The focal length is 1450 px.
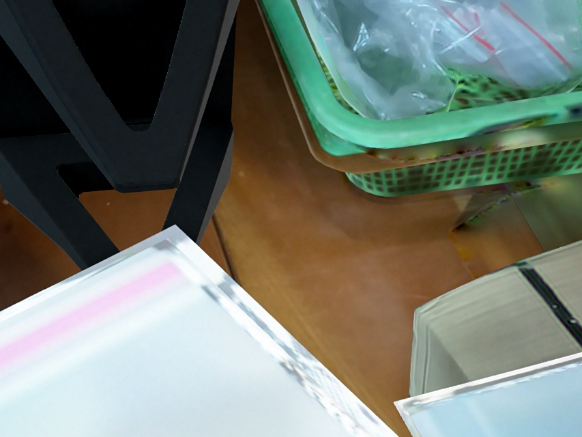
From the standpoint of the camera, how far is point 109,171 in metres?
0.34

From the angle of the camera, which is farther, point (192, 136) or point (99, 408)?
point (192, 136)

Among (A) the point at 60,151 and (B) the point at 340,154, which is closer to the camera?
(A) the point at 60,151

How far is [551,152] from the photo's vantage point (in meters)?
0.78

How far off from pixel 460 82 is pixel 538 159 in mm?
64

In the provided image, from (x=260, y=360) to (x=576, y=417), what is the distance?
0.27 m

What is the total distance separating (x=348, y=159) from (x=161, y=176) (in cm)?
39.1

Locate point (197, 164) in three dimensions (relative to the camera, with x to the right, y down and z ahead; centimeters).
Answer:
(-2.6, -1.5, 40.6)

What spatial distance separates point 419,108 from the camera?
0.79 metres

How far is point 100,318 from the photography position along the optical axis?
13.06 inches

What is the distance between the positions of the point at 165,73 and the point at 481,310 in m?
0.26

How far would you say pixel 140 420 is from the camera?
312 millimetres

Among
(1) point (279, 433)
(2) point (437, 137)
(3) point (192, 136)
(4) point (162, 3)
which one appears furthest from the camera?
(2) point (437, 137)

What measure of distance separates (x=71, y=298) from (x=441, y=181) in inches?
18.03

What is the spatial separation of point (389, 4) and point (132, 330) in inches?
19.65

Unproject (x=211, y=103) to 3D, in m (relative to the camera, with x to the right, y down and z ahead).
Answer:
(-0.023, -0.033, 0.419)

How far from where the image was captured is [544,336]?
61.2 centimetres

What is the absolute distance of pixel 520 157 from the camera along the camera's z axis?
0.77 metres

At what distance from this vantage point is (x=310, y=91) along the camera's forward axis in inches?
28.52

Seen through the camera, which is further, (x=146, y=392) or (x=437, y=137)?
(x=437, y=137)

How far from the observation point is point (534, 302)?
2.053 ft

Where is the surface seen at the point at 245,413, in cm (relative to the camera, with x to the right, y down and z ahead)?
(-1.0, 4.2, 31.6)

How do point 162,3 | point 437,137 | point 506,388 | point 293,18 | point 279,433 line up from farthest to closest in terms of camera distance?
1. point 293,18
2. point 437,137
3. point 506,388
4. point 162,3
5. point 279,433
